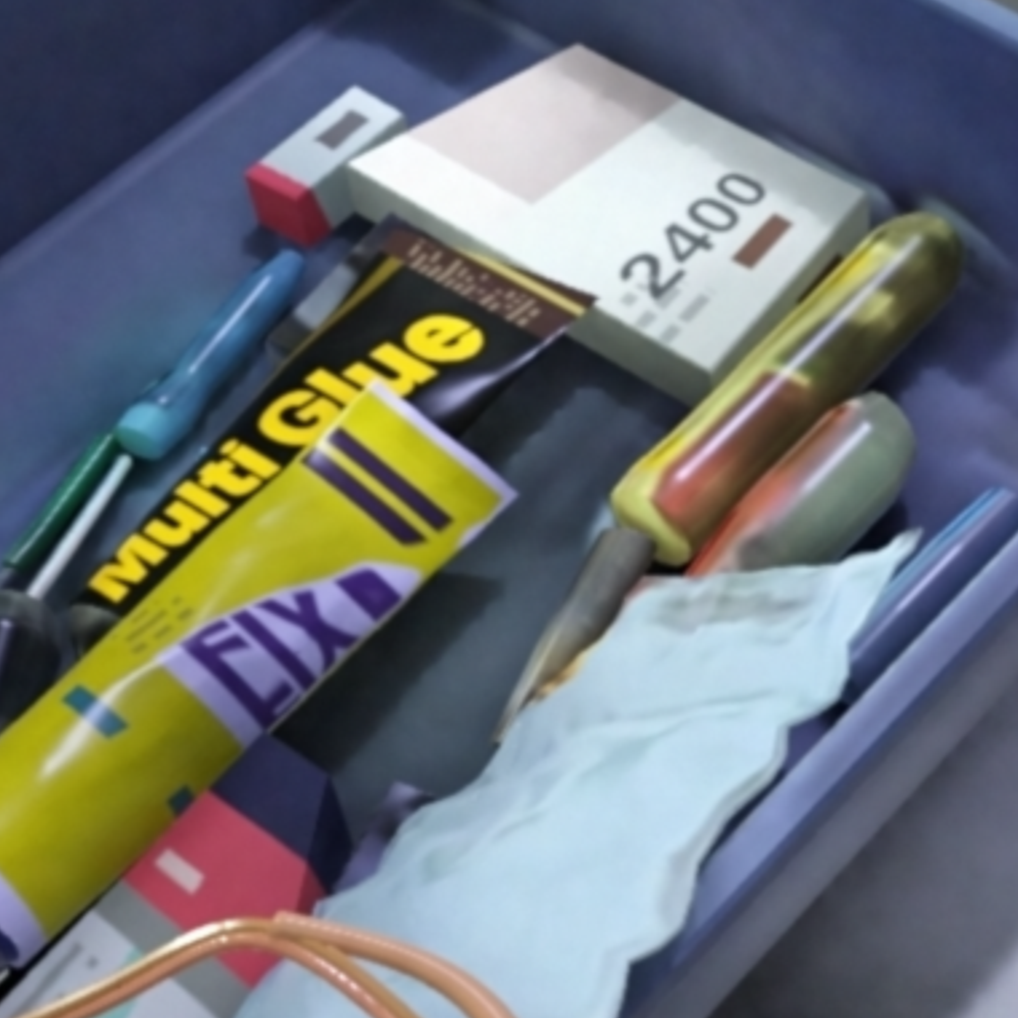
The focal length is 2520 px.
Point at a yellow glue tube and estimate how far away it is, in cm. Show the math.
Location: (146, 697)
Edges: (131, 611), (252, 741)
Span in pixels = sqrt((252 - 131)^2 + (741 - 611)^2) = 178 px
True span: about 3.0 cm
Depth = focal length * true span / span in pixels = 2520 * 3.0 / 178 = 42.5 cm
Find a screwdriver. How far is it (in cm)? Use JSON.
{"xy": [906, 261], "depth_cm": 48.7}
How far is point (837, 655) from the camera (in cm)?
38.9
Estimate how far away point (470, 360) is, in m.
0.482
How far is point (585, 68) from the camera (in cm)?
53.5
